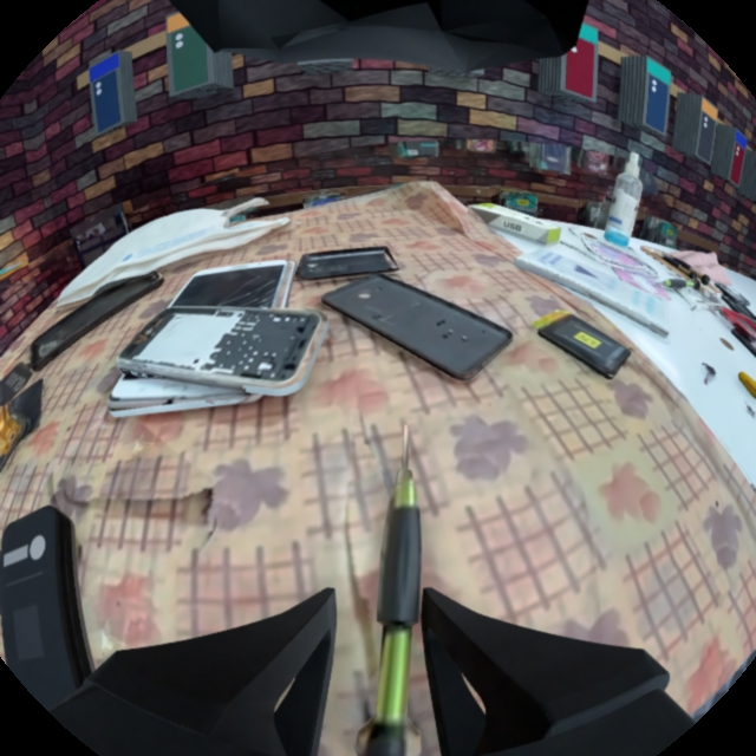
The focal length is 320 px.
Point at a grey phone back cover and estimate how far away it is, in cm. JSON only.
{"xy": [429, 340], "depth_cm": 19.8}
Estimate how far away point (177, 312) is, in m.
0.214
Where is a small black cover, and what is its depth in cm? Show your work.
Location: (362, 262)
Edges: (296, 268), (393, 258)
Size in pixels = √((393 − 296)² + (268 − 258)²) = 98 px
True size ≈ 9.0 cm
Distance from the camera = focal length × true size / size in pixels = 320 × 9.0 / 98 = 29.4 cm
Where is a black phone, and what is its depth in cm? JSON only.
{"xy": [70, 552], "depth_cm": 8.2}
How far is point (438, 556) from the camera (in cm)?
10.3
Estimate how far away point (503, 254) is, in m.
0.322
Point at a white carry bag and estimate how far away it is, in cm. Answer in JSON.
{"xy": [163, 233], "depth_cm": 36.3}
